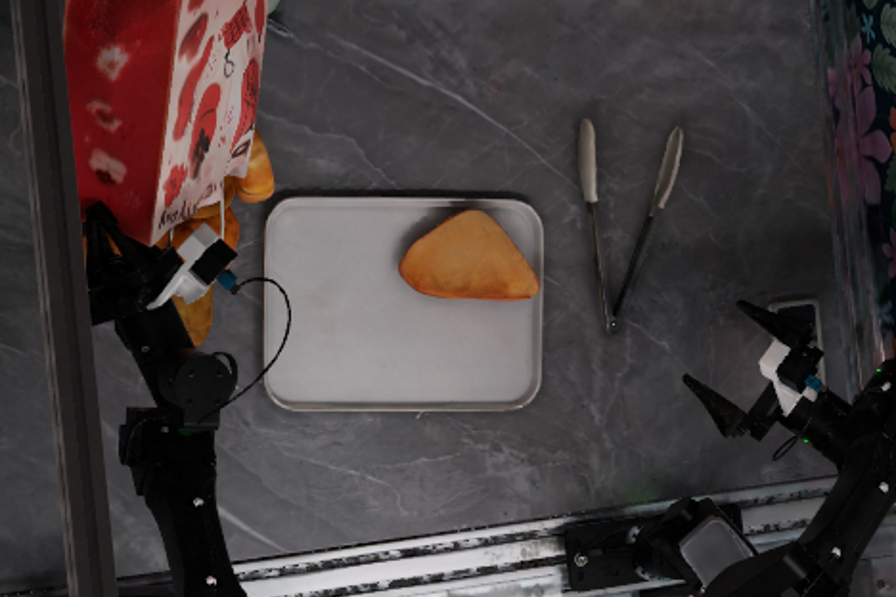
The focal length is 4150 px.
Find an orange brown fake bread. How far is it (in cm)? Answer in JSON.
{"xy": [464, 261], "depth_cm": 429.8}
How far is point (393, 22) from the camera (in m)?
4.30
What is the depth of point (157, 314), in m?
3.92
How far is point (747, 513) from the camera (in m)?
4.44
